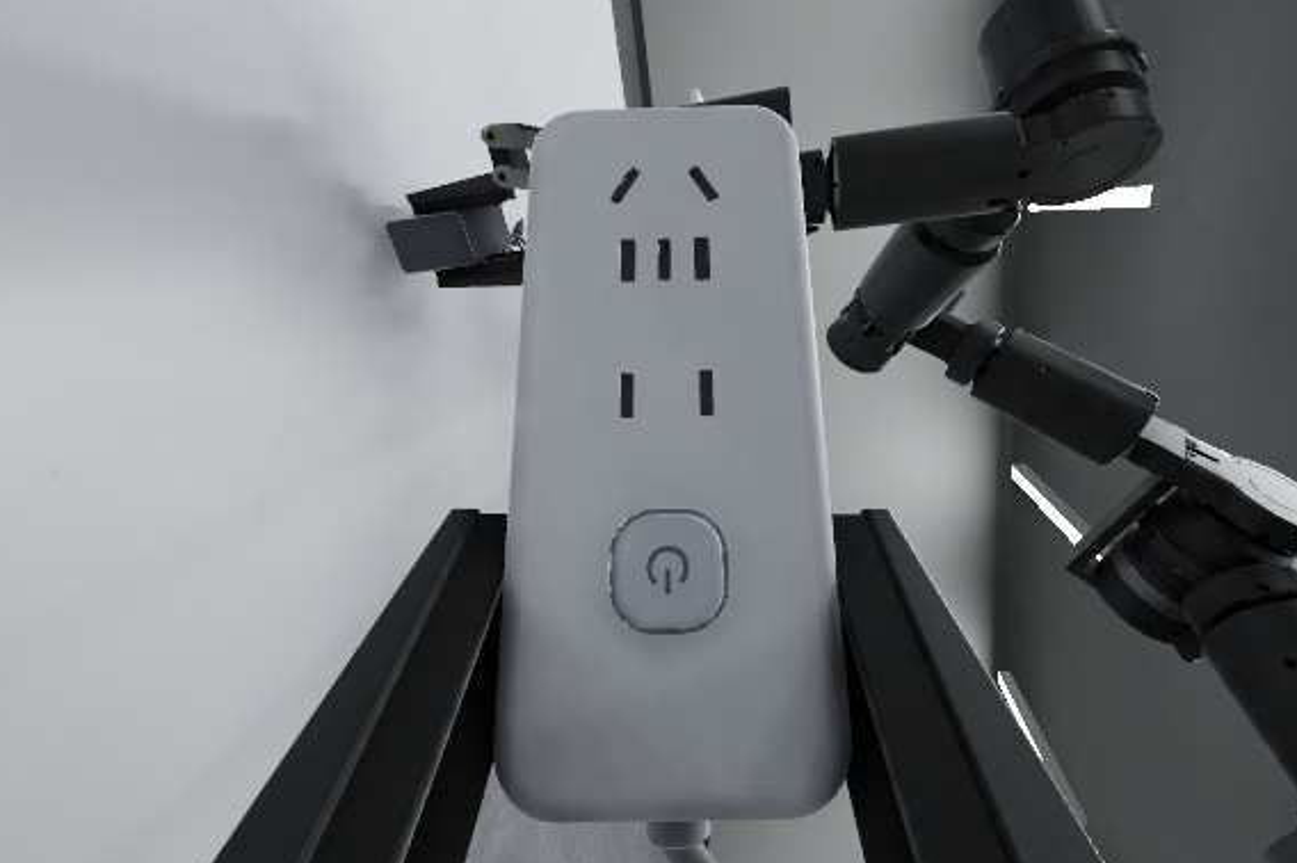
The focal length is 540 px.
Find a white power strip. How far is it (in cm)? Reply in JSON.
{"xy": [640, 480], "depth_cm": 8.3}
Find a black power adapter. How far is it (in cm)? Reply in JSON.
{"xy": [416, 238], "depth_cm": 30.2}
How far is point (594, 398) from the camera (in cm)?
8.6
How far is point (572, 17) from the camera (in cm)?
67.2
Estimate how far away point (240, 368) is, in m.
0.234
